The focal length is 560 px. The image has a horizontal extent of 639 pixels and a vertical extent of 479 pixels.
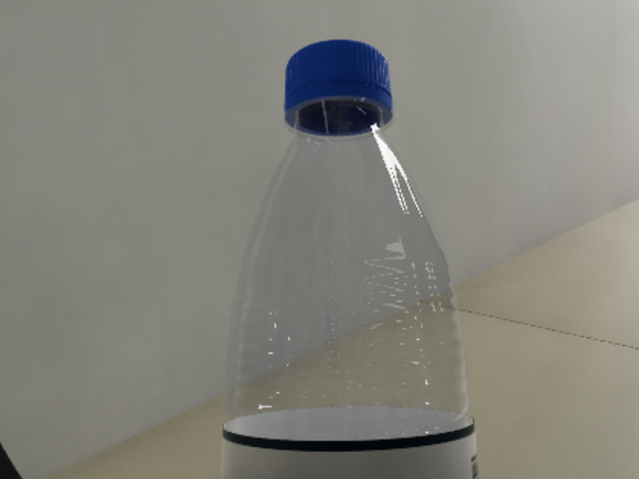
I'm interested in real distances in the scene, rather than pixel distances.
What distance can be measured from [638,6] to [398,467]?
1346mm

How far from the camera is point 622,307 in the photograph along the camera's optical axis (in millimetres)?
593

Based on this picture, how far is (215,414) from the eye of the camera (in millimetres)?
413

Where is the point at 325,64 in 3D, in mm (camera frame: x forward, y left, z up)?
(148, -2, 47)

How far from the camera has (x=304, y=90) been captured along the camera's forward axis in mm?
149

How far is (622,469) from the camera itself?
332 mm

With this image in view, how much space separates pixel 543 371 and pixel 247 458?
388mm

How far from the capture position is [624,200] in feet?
3.95

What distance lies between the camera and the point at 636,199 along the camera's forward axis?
4.186 feet

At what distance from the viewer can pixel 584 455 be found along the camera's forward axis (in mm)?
346

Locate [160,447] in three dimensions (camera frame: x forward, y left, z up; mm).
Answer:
(375, 101, -131)

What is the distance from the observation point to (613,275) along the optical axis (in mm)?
706

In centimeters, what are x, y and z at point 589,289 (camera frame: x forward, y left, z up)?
(65.7, -31.6, -5.6)

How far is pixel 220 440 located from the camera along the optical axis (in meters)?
0.38
